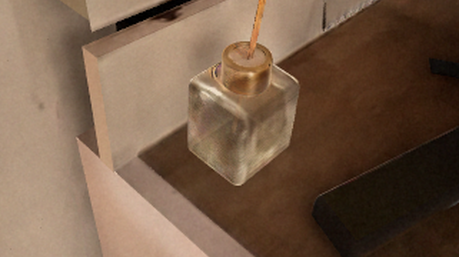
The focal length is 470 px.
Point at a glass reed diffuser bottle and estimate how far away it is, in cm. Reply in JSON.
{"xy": [240, 119], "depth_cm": 27.8}
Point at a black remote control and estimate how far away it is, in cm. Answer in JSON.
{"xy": [402, 206], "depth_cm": 29.9}
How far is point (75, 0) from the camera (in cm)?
25.0
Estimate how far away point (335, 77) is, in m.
0.421
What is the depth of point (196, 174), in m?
0.319
